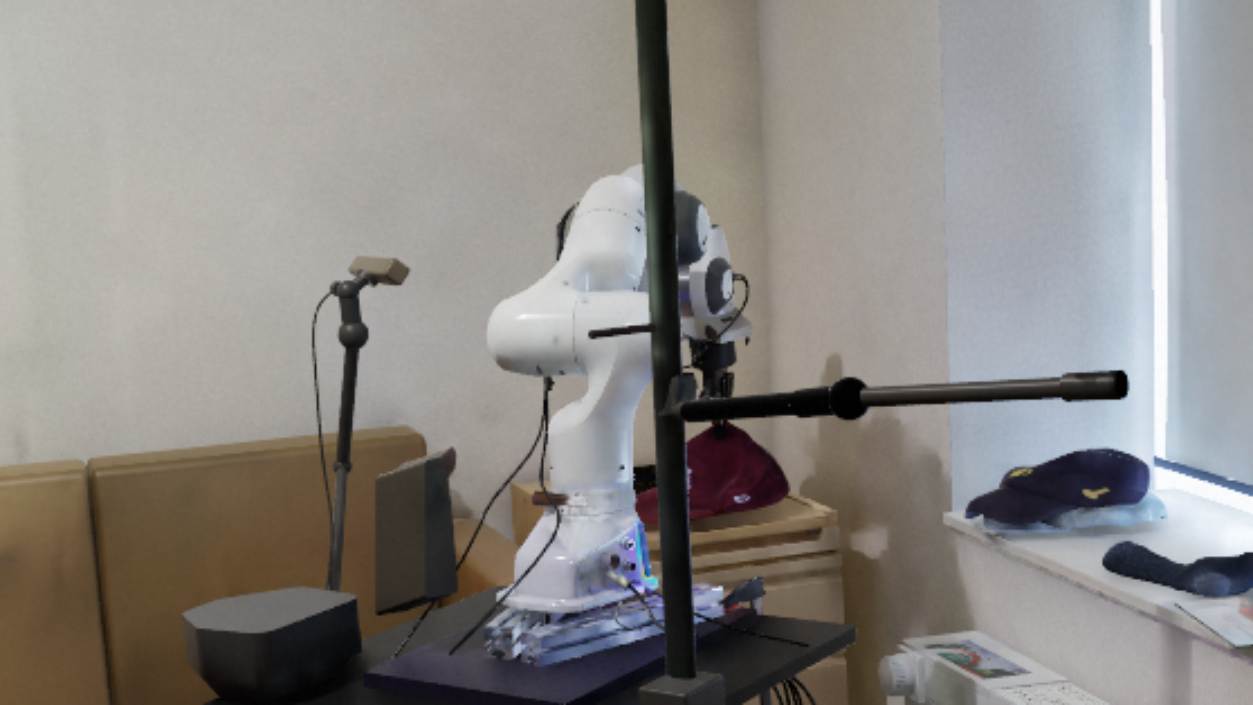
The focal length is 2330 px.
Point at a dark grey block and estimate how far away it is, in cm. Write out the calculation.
Position in the image: (290, 634)
Edge pixels: (186, 659), (359, 632)
Size in pixels = √((359 − 186)² + (659 − 632)²) = 175 px
Actual size ≈ 22.2 cm
Depth = focal length × actual size ÷ size in pixels = 2330 × 22.2 ÷ 175 = 295.6 cm
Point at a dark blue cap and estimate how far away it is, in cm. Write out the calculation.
Position in the image: (1114, 477)
Edge pixels: (970, 502), (1149, 469)
Size in pixels = √((1149 − 970)² + (502 − 469)²) = 182 px
Actual size ≈ 26.2 cm
Depth = focal length × actual size ÷ size in pixels = 2330 × 26.2 ÷ 182 = 335.4 cm
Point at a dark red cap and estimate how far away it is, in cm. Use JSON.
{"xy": [721, 465], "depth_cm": 384.3}
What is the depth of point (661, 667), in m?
2.945
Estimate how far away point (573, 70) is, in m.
4.163
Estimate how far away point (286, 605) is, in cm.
300.4
